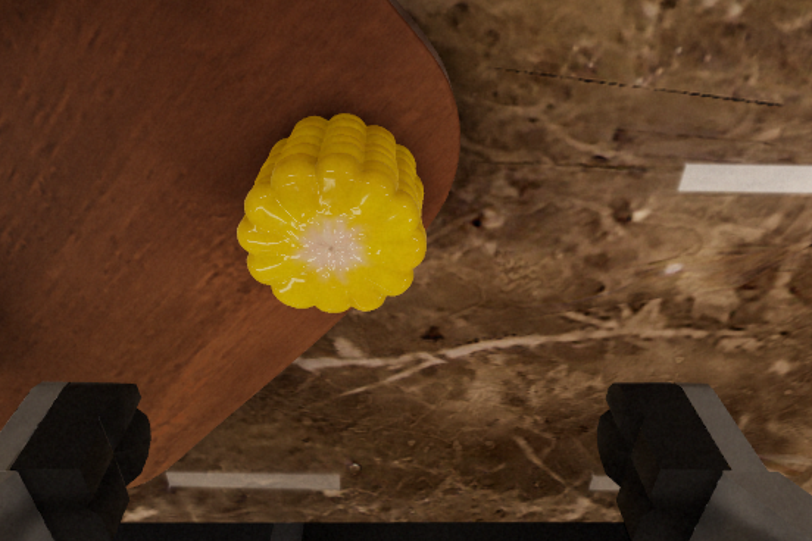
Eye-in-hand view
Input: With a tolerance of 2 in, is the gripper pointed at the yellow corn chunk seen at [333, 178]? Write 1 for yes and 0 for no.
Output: 1
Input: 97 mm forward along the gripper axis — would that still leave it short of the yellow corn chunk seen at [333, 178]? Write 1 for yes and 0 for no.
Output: 0
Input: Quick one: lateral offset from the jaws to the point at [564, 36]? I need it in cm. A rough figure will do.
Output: Right 5 cm
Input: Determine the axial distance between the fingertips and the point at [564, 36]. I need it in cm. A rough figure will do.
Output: 9 cm
